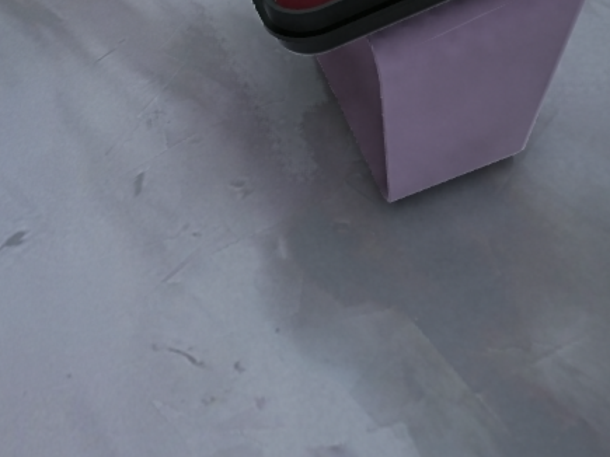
At what distance from the camera does the point at (180, 290) appear?
Answer:
around 239 mm
Give me the range from the camera to the point at (30, 223).
Answer:
around 278 mm
The point at (212, 196) and the point at (379, 379): which is further from the camera?
Answer:
the point at (212, 196)
Between the point at (180, 290) and the point at (386, 192), what's the distance?
Answer:
around 116 mm
Give the depth of the point at (386, 192) relative to the camera.
Answer:
around 229 mm
Pick the nearer of the point at (314, 307) and the point at (368, 60).
Answer:
the point at (314, 307)
